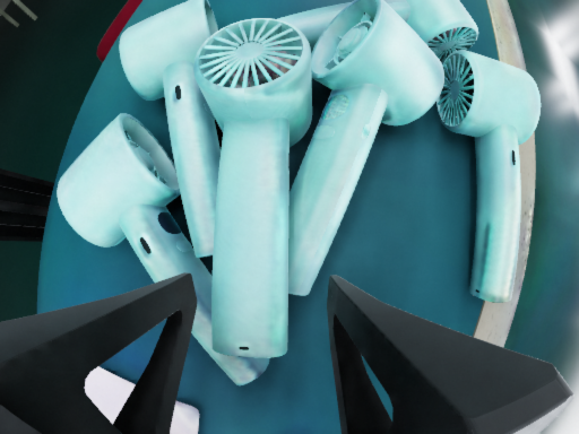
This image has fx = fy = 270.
What's the length of the vector from the handheld fan at pixel (253, 219) to pixel (17, 150)? Tell me briefly.
Answer: Looks like 173.2 centimetres.
If I drew a straight line from pixel (7, 211) to pixel (170, 266), how long would it be? Tell me briefly.
Answer: Approximately 37.4 centimetres.
Camera-wise, the handheld fan at pixel (253, 219) or pixel (17, 150), which is closer? Tell me briefly.
Answer: Looks like the handheld fan at pixel (253, 219).
In this picture, how far from the camera is pixel (6, 199)? Tell me briefly.
Answer: It's about 23.1 centimetres away.
I need to know which is nearer the camera, pixel (7, 211) or pixel (104, 293). Tell me briefly.
Answer: That's pixel (104, 293).
What's the 3D distance pixel (104, 293) to pixel (486, 217)? Tell me briefly.
Answer: Roughly 24.5 centimetres.
What's the camera's distance to pixel (486, 217)? Tell me briefly.
Answer: 12.6 centimetres or so.
